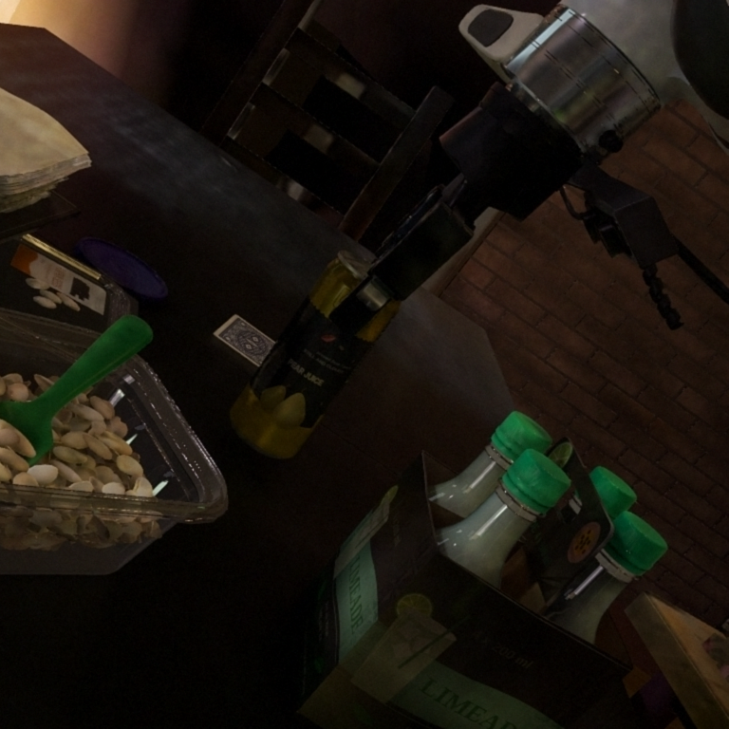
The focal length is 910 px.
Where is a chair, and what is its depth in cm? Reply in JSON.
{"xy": [326, 140], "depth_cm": 190.3}
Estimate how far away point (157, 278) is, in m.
0.830
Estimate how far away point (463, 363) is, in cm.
131.9
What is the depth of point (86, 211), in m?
0.895
